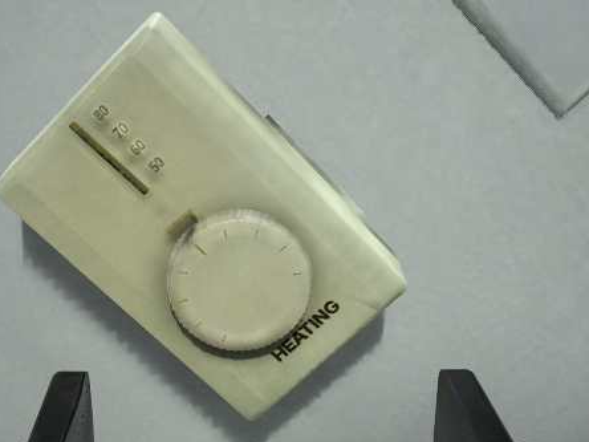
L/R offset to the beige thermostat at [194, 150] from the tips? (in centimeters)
2 centimeters left
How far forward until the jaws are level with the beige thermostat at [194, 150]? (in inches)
3 inches
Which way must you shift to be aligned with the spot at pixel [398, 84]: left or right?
right
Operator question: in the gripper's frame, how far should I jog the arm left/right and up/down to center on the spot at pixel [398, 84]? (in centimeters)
5 centimeters right, 5 centimeters up
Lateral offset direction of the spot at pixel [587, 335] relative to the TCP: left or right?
right
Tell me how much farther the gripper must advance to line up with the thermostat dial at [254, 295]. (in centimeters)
6 centimeters
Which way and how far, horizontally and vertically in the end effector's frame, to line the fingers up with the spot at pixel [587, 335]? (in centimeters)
12 centimeters right, 4 centimeters down
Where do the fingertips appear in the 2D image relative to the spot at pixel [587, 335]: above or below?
below
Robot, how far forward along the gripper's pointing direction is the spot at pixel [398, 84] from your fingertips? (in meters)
0.11 meters
